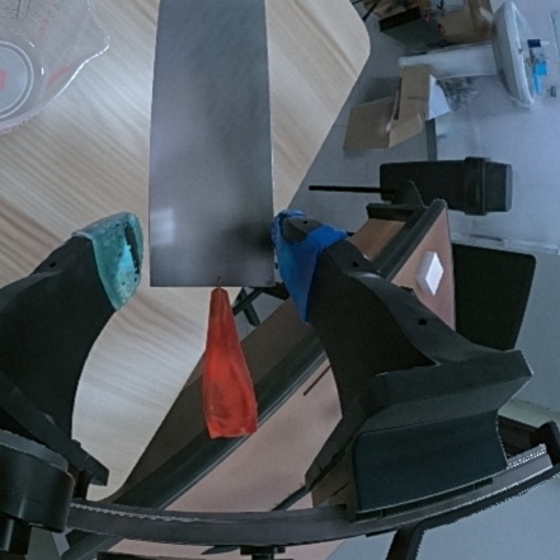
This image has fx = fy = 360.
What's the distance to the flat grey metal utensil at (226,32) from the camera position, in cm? 11.1 centimetres
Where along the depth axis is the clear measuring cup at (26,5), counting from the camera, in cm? 11.5 centimetres
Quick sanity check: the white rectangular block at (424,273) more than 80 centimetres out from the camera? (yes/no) No
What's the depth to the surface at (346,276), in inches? 3.2 inches
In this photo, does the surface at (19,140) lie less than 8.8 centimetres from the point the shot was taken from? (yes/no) No
